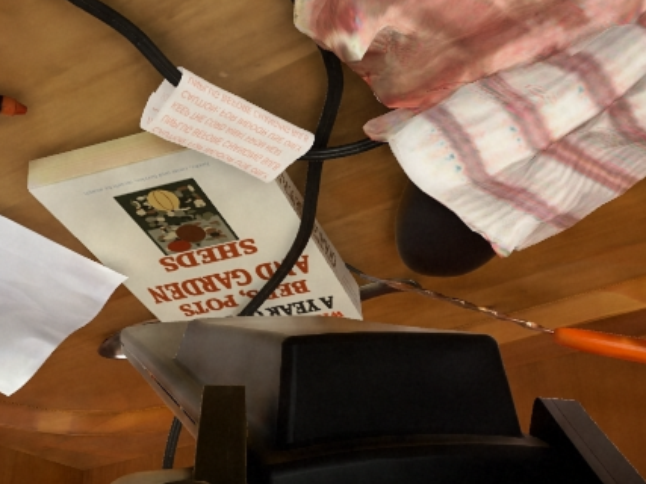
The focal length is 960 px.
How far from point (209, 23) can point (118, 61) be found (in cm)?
4.2

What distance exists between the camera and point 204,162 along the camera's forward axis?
1.344ft

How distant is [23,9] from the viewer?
1.136 feet

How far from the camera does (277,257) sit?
0.479 meters

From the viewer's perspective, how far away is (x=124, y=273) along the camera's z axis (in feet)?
1.585

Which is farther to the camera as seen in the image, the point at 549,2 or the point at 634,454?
the point at 634,454

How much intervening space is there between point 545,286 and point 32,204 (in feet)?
0.957

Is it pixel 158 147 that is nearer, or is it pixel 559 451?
pixel 559 451

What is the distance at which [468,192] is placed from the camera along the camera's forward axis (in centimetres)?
40.5

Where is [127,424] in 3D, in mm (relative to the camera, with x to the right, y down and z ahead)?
(-151, 141, 730)

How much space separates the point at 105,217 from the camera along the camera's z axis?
0.440 metres

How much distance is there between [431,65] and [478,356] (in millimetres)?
211

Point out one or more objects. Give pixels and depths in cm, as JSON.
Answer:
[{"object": "black cable", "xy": [253, 148], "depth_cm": 39.4}]

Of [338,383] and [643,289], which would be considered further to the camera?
[643,289]

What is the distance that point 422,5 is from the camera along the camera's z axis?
1.070 feet

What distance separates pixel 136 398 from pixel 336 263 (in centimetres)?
27.4

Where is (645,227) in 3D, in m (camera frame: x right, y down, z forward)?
(0.165, -0.007, 0.507)

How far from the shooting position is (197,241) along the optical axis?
0.461 meters
